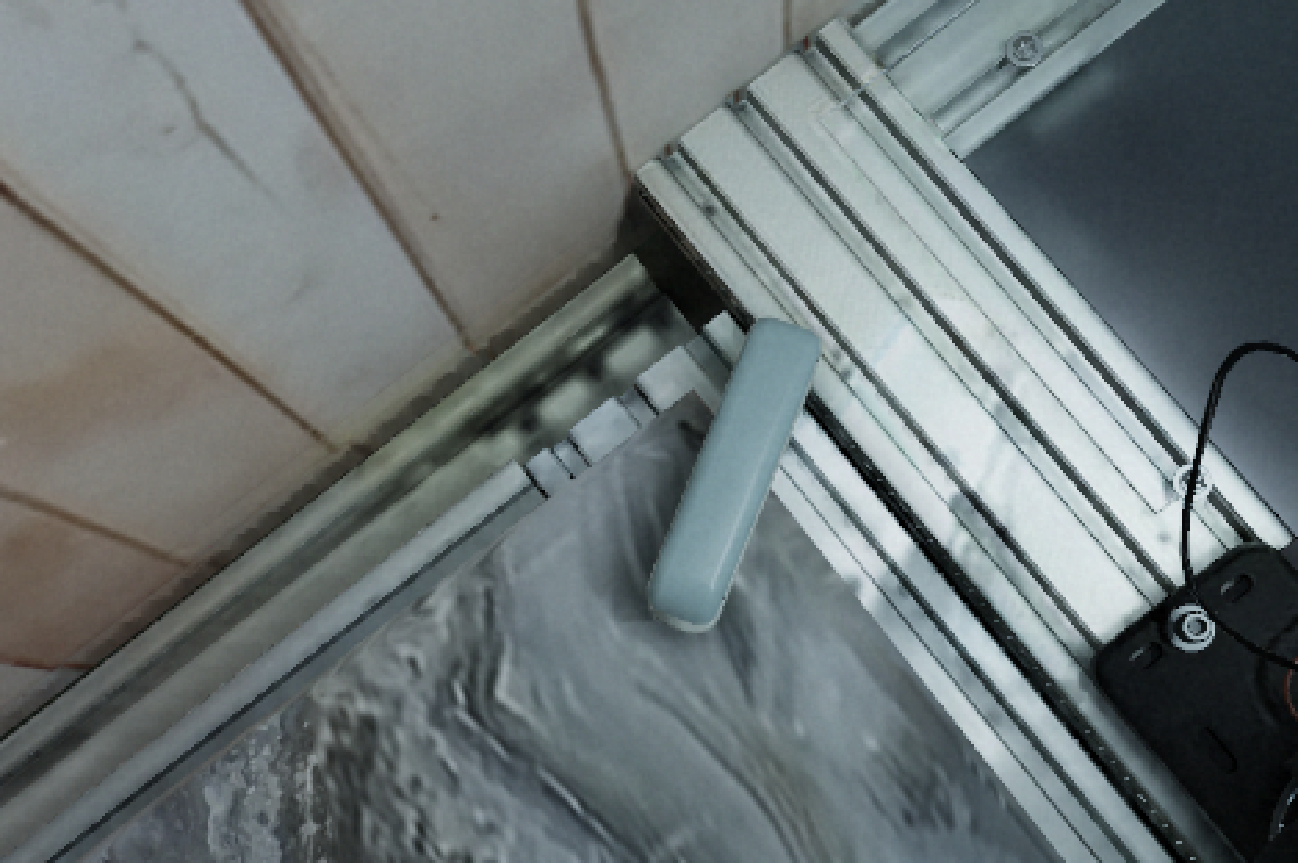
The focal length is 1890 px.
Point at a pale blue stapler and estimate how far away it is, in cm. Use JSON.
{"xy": [743, 474], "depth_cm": 60.0}
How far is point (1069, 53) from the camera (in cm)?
63.5
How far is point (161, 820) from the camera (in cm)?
65.6
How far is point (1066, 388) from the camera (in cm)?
62.5
